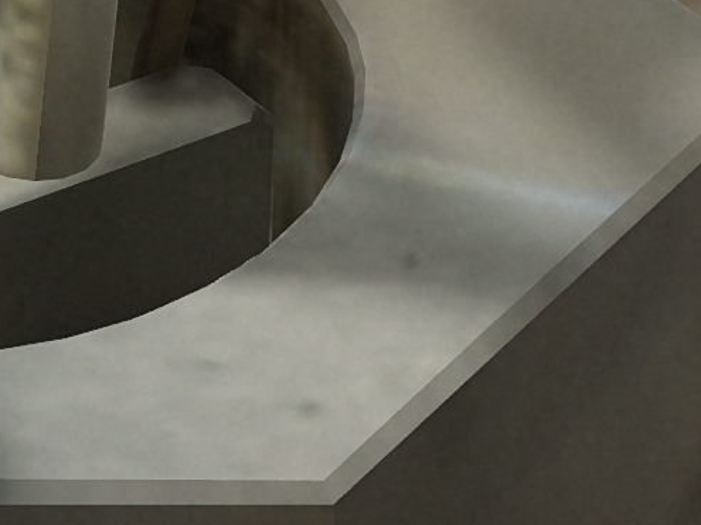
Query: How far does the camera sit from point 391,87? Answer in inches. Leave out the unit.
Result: 19.5
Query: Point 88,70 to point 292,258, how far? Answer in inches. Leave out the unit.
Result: 1.1
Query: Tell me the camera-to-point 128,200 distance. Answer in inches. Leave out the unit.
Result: 20.1
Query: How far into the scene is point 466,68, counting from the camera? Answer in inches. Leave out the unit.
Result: 19.6
